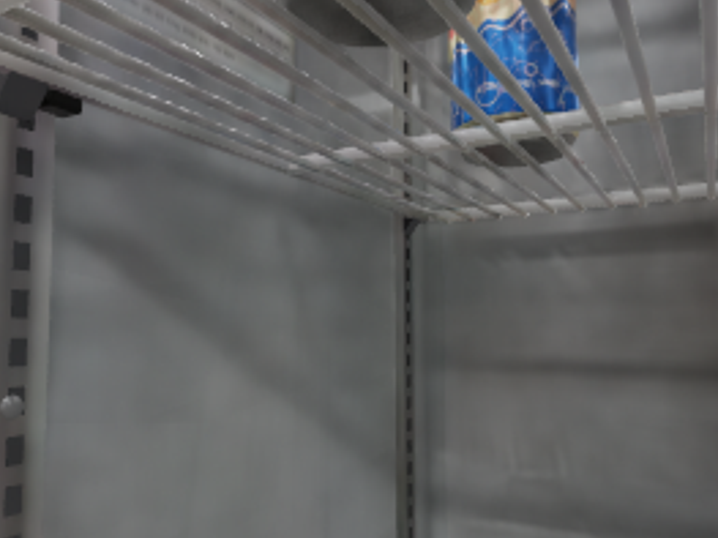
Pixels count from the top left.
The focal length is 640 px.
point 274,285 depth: 30.1 cm
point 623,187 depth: 41.0 cm
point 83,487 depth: 20.3 cm
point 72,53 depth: 20.9 cm
